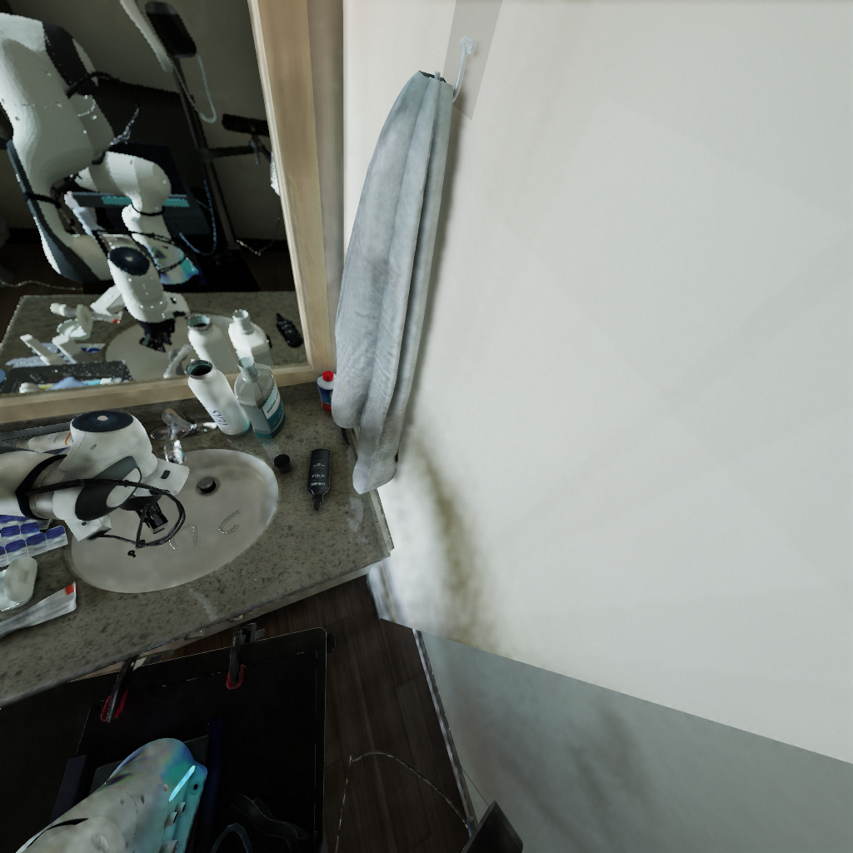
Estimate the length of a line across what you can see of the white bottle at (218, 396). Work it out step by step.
True size: about 7.6 cm
Edge pixels: (204, 406), (230, 389)
Apparent size = sqrt((230 - 204)^2 + (406 - 389)^2) = 31 px
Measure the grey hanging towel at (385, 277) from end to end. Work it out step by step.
True size: about 49.1 cm
Edge pixels: (354, 488), (417, 72)
Apparent size = sqrt((417 - 354)^2 + (488 - 72)^2) = 421 px
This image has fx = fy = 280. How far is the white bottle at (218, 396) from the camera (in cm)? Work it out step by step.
Depth = focal length * true size / apparent size = 280 * 7.6 / 31 = 68.6 cm
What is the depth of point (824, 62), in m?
0.07
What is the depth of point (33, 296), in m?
0.49
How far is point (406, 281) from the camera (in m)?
0.26
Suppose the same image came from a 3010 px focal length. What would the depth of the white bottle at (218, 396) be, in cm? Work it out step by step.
Depth = focal length * true size / apparent size = 3010 * 7.6 / 31 = 737.9 cm
